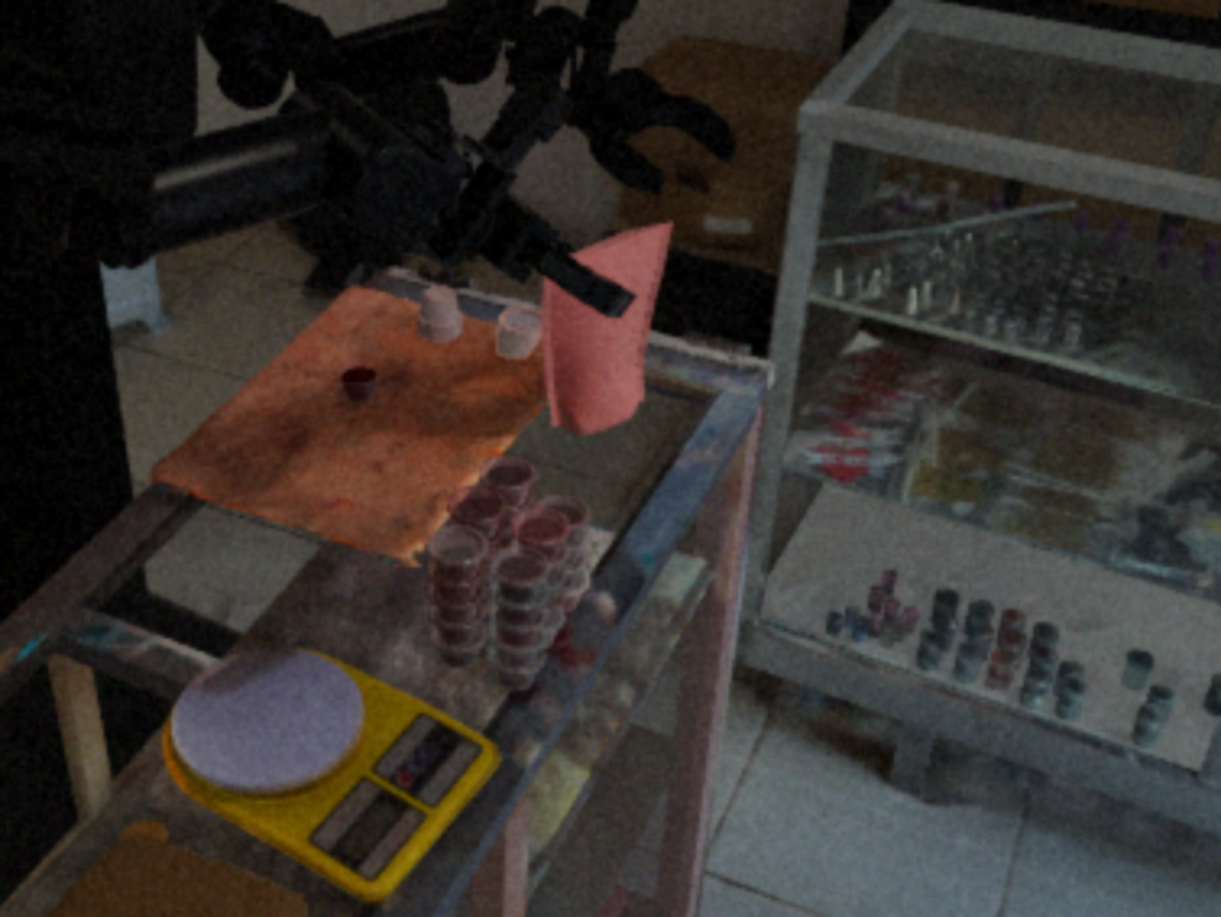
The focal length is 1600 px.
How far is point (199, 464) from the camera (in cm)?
149.8
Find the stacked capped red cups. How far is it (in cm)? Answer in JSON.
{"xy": [464, 623], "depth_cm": 125.9}
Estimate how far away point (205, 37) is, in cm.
180.9
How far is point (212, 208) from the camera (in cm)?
116.6
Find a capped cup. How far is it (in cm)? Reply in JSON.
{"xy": [552, 533], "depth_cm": 123.9}
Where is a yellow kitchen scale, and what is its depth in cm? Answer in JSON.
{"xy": [348, 776], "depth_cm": 116.2}
